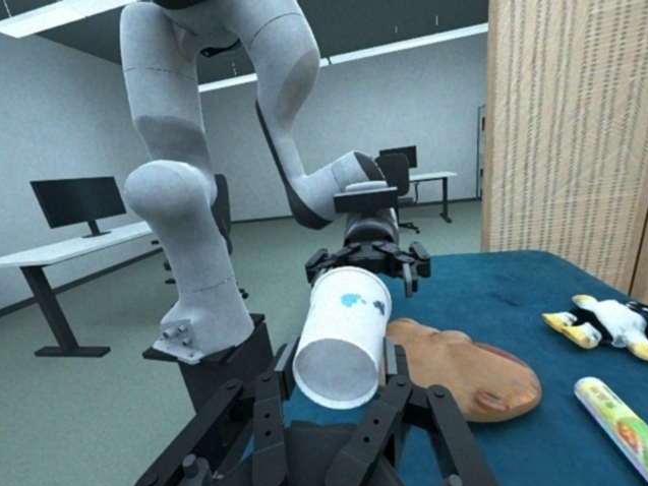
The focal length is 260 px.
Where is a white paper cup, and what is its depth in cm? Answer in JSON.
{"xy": [338, 330], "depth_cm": 15.7}
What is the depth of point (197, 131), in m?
0.488
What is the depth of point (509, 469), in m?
0.295
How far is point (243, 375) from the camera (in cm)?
57.1
